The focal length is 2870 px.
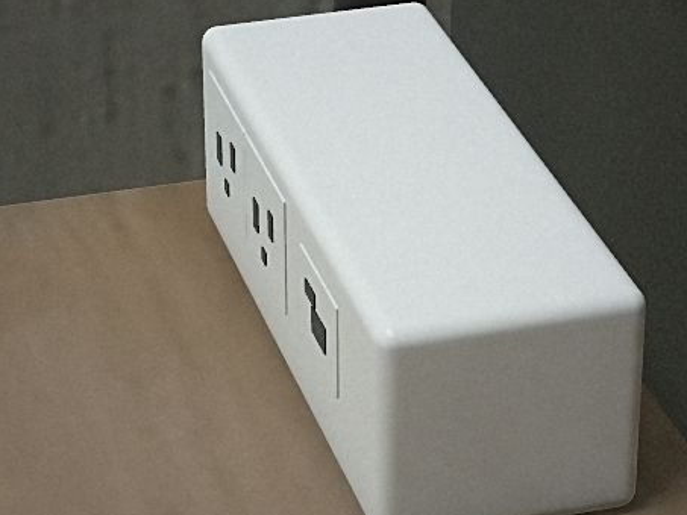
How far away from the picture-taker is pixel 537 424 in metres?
0.522

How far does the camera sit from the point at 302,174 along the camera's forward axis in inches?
21.90

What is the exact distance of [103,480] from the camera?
0.548 meters

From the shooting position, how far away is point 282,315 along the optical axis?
0.577m

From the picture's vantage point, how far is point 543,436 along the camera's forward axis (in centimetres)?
52.4

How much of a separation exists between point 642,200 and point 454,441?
0.122 meters

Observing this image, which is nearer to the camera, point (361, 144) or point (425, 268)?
point (425, 268)

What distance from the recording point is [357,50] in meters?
0.605

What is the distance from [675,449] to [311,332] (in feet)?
0.244

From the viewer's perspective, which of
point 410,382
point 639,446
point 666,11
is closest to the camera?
point 410,382

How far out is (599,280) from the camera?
0.520 metres

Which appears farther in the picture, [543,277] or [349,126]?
[349,126]

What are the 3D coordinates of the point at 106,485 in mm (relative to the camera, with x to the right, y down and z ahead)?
(-45, 43, 547)

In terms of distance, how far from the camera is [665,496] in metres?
0.544

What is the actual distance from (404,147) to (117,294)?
0.080 m

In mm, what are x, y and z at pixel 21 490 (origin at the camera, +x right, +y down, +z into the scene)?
(-61, 44, 546)

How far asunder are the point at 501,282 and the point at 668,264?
10.1cm
